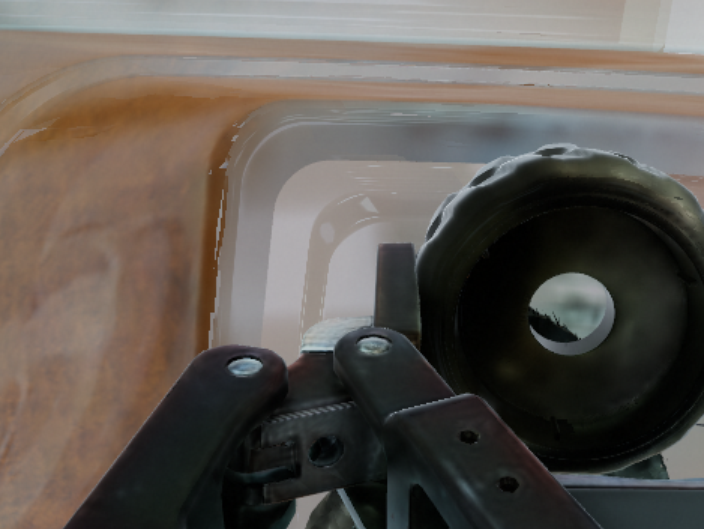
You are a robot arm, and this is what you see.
- Estimate depth: the spot at pixel <667, 526>.
- 92 millimeters
- camera to the spot at pixel <593, 178> distance pls
- 136 millimeters
- Work out how far the spot at pixel <455, 346> is from the camera's viewpoint.
- 144 millimeters
- Depth of the spot at pixel <550, 403> from the viewer?
- 155 millimeters
- At what distance from the camera does the spot at pixel <415, 311> appear?
- 138 millimeters
